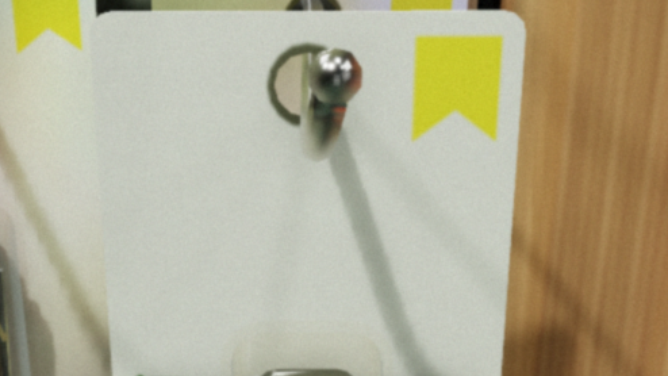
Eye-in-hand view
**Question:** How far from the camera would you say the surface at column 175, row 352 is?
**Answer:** Close to 13.7 centimetres.

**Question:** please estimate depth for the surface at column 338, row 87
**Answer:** It's roughly 8.1 centimetres from the lens.

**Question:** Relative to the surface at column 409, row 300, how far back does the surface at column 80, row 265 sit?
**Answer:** 4.9 centimetres farther.

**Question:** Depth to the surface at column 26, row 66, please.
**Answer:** Roughly 17.0 centimetres from the viewpoint.

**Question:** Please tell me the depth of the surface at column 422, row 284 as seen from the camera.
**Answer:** Around 13.5 centimetres.

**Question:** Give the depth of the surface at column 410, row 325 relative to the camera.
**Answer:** 13.7 centimetres from the camera.

